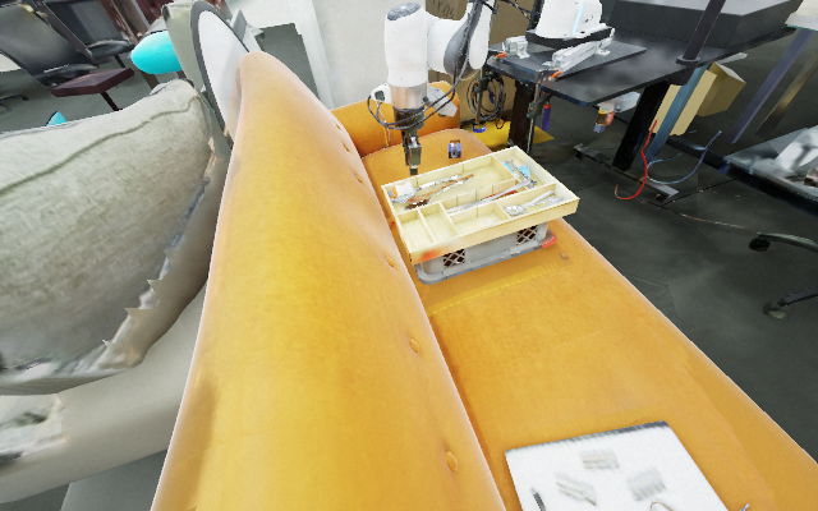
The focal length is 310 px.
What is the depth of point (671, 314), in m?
1.194
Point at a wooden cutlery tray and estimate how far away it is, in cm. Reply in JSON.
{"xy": [430, 233], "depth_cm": 77.4}
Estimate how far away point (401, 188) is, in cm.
90.1
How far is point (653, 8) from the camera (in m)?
1.130
